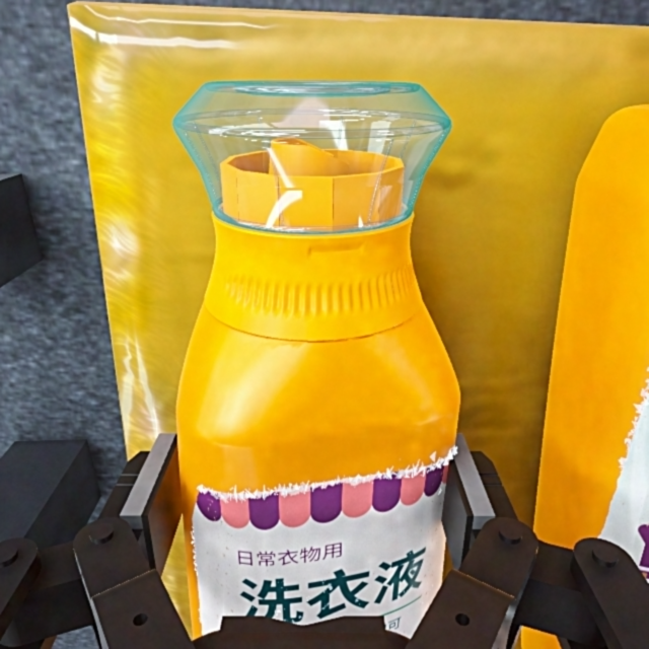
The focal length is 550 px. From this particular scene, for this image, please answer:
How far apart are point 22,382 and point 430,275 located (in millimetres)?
1020

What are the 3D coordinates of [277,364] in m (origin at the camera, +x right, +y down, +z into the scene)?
(-0.010, 0.009, 0.122)

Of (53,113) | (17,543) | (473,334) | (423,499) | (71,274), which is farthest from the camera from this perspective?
(71,274)

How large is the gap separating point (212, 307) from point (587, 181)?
0.339 ft

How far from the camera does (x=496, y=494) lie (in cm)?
14.2

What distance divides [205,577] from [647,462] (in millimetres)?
121

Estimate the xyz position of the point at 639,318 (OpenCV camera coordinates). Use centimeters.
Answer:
(7.5, -0.1, 13.1)

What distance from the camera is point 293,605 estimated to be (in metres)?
0.149

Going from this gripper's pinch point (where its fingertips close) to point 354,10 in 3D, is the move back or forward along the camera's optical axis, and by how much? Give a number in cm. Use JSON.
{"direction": "forward", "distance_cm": 60.1}

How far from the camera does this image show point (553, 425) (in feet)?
0.573

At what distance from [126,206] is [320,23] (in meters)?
0.082

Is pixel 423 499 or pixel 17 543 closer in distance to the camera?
pixel 17 543

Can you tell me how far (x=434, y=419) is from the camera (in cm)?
13.3

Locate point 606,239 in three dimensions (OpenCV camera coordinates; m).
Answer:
(0.070, -0.021, 0.137)

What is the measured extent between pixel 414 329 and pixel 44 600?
3.95 inches

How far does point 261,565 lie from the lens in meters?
0.141

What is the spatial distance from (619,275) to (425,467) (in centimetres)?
6.7

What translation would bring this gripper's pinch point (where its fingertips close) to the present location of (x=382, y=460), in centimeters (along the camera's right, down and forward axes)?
(1.8, -0.7, -3.5)

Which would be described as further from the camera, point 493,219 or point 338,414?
point 493,219

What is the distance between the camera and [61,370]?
1001 millimetres

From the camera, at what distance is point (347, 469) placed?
132 mm

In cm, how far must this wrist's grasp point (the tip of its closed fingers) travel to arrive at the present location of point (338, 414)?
4.8

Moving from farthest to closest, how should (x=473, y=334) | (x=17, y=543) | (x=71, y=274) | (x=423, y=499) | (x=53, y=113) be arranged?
(x=71, y=274) → (x=53, y=113) → (x=473, y=334) → (x=423, y=499) → (x=17, y=543)

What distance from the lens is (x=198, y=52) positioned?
159 millimetres

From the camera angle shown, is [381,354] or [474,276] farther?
[474,276]

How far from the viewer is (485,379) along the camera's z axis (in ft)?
0.671

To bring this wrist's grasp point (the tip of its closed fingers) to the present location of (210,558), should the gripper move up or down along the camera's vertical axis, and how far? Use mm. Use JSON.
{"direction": "down", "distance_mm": 22}
